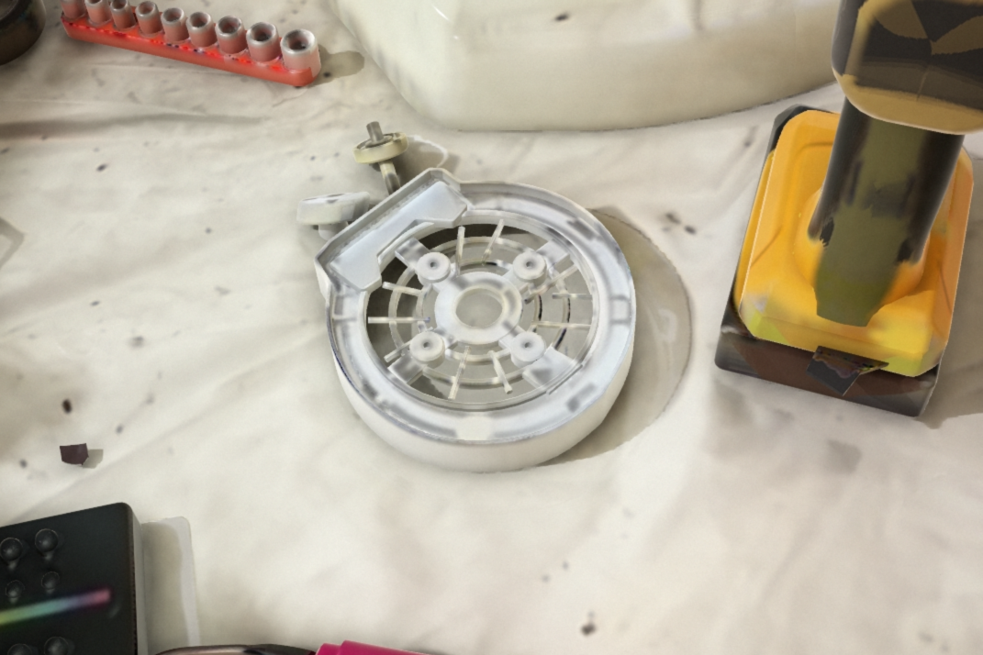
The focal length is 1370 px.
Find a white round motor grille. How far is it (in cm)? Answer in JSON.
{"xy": [518, 435], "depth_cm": 46.7}
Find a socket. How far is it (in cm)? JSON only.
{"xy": [296, 58], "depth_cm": 57.6}
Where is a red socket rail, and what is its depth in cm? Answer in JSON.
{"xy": [106, 36], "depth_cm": 60.7}
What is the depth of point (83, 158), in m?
0.577
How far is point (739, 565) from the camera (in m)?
0.451
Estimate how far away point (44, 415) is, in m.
0.508
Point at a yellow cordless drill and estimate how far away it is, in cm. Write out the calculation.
Pixel: (879, 285)
Endpoints: (763, 162), (968, 214)
Span in pixels = √((968 − 763)² + (214 − 162)²) = 211 px
Actual span ≈ 7.2 cm
Distance = focal length × actual span / span in pixels = 1370 × 7.2 / 211 = 46.7 cm
